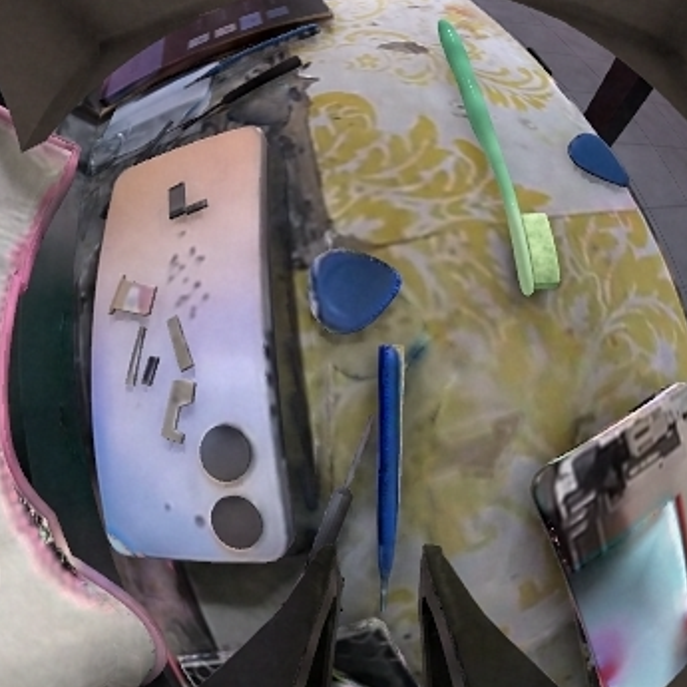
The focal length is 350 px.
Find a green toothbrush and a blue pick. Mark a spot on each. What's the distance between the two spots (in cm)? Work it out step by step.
Green toothbrush: at (532, 251), depth ≈ 10.3 cm
Blue pick: at (359, 291), depth ≈ 11.6 cm
Gap across the image ≈ 5.9 cm
Depth gap = 11.6 − 10.3 = 1.3 cm
Straight-line distance = √(gap across the image² + depth gap²) = √(5.9² + 1.3²) = 6.0 cm
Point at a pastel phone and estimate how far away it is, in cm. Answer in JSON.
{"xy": [156, 512], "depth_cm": 9.9}
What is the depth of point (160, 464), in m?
0.101
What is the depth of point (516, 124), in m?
0.125
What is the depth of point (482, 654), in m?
0.044
